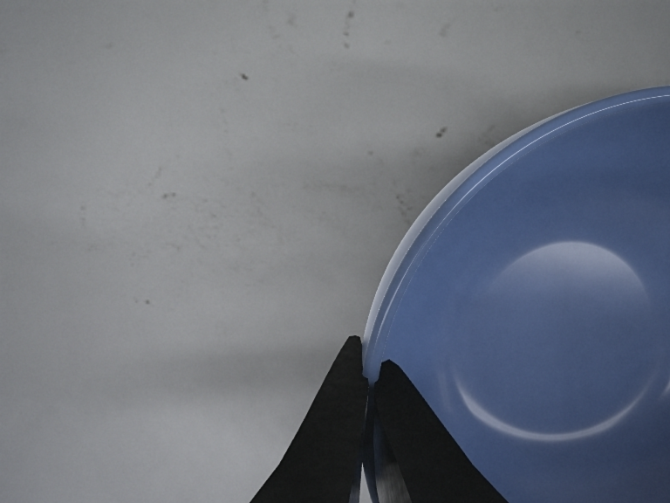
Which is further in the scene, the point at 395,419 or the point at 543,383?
the point at 543,383

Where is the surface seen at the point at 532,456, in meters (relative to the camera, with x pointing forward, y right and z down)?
(0.188, 0.059, 0.061)

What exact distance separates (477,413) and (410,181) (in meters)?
0.080

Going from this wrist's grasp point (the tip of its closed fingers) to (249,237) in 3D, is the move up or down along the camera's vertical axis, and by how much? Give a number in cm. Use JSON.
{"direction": "up", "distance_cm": 3.1}

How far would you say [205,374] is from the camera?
0.709 feet

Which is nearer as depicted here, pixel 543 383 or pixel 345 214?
pixel 543 383

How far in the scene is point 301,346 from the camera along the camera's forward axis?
0.719 ft

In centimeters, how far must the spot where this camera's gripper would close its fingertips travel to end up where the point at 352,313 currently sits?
7.9

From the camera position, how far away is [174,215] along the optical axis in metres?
0.207

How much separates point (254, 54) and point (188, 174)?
4.4 centimetres

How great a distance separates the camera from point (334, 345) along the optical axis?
0.221 meters

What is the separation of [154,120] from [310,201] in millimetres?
57

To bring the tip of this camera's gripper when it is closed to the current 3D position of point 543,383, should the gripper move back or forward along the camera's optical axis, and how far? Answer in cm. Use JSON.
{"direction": "forward", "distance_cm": 4.5}

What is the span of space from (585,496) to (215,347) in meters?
0.125

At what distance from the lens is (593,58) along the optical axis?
220 mm

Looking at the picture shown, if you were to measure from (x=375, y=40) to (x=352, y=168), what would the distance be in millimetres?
43

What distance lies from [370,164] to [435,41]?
47mm

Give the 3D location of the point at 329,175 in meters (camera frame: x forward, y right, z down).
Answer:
(0.213, -0.002, -0.026)

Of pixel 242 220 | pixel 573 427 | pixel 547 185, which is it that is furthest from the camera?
pixel 242 220

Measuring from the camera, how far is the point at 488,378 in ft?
0.606

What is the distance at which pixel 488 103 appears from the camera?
217 mm

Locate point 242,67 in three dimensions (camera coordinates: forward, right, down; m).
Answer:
(0.204, -0.030, -0.060)

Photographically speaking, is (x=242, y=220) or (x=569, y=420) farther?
(x=242, y=220)

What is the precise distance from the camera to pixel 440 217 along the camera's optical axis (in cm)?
12.2

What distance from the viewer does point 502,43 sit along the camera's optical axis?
21.5cm

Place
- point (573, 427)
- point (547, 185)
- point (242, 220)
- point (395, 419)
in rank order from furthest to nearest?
1. point (242, 220)
2. point (573, 427)
3. point (547, 185)
4. point (395, 419)

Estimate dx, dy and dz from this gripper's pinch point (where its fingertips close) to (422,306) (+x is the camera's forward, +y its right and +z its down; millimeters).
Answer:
(31, 17, -12)
